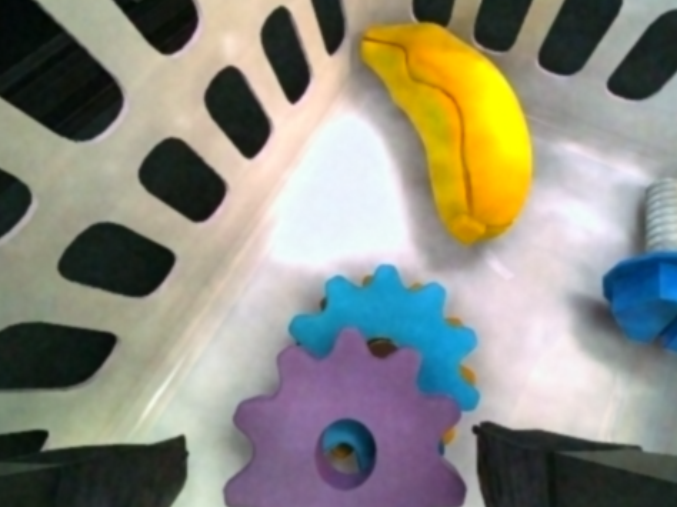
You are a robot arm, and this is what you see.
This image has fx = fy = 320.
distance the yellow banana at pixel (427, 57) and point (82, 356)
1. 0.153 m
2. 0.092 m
1

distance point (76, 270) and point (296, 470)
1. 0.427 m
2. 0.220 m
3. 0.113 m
3

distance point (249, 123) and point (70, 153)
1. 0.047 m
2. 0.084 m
2

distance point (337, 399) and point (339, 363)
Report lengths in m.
0.008 m.

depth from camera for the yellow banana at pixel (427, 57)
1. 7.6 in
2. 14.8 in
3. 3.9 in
3

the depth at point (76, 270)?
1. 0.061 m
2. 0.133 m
2

